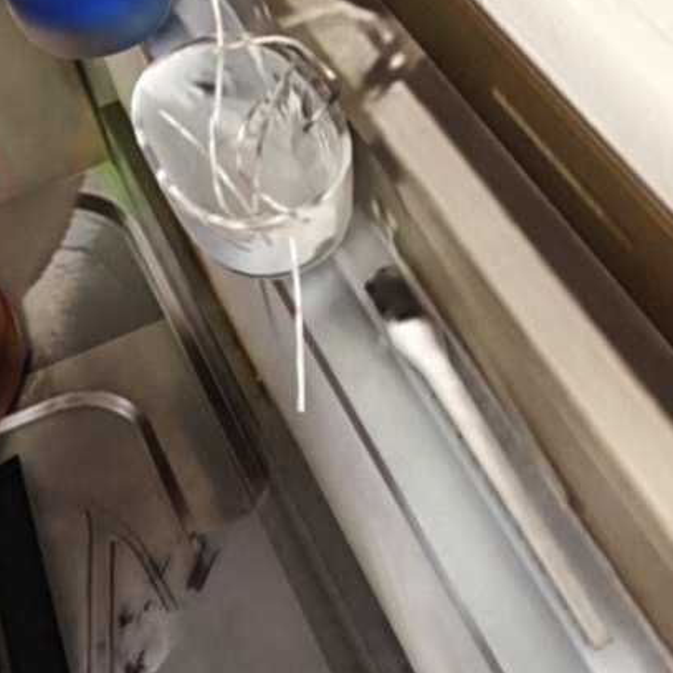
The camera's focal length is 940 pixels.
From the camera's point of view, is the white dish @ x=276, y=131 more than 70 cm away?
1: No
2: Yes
1

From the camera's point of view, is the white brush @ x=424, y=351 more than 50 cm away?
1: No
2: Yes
1

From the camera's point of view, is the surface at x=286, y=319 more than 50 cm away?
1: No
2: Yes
1

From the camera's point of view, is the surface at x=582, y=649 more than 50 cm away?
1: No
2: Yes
1

